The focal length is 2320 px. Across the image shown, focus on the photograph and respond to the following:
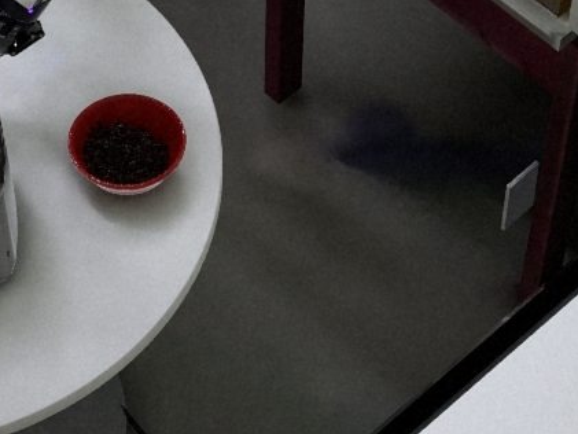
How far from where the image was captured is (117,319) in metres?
3.108

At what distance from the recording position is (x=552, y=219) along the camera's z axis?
3784 millimetres

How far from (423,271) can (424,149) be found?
268mm

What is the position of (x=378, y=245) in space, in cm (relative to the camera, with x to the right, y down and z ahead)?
(15.8, 5.0, 409.7)

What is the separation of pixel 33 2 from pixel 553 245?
1.168 m

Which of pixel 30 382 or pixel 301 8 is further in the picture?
pixel 301 8

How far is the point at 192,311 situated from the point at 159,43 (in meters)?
0.749

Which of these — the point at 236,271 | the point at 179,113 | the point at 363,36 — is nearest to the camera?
the point at 179,113

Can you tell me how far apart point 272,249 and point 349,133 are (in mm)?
293

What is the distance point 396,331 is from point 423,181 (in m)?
0.325

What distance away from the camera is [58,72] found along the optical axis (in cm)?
335.1

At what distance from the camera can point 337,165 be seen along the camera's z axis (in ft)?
13.766

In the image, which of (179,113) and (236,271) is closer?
(179,113)

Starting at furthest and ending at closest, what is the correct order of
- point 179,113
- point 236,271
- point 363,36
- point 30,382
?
point 363,36 > point 236,271 > point 179,113 > point 30,382

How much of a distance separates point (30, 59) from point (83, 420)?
0.745 metres

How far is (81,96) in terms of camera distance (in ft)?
10.910

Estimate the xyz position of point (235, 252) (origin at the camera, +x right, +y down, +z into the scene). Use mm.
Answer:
(-94, 62, 4082)

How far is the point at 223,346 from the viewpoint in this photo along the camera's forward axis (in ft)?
13.018

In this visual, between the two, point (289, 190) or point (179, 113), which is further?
point (289, 190)

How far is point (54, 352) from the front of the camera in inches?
121.11

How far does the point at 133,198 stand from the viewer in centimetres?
322.4

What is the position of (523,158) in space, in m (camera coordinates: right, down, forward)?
(0.427, -0.106, 4.214)

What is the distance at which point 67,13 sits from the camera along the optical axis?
3.416 metres
